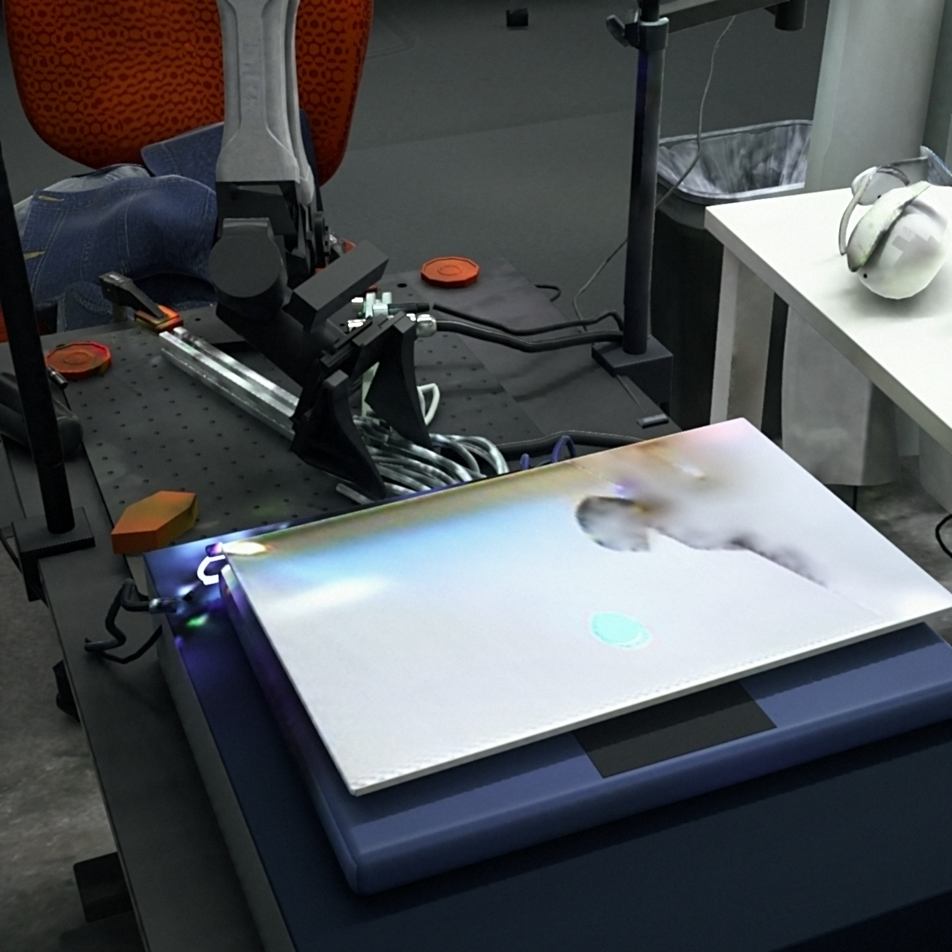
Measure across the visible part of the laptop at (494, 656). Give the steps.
Physical size ≈ 41.0 cm
Opposite edges: (277, 723), (886, 538)
Apparent size = √((886 − 277)² + (723 − 538)²) = 636 px
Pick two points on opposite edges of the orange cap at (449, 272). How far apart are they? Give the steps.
Physical size ≈ 6.2 cm
Opposite edges: (420, 272), (478, 272)
Apparent size = 478 − 420 = 58 px
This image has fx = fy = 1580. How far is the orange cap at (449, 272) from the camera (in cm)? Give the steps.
Distance from the camera = focal length × physical size / apparent size = 1580 × 6.2 / 58 = 168.9 cm
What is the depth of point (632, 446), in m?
1.13
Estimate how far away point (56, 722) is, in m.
2.22
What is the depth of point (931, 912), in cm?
83.6
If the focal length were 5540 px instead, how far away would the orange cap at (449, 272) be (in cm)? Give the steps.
Distance from the camera = focal length × physical size / apparent size = 5540 × 6.2 / 58 = 592.2 cm
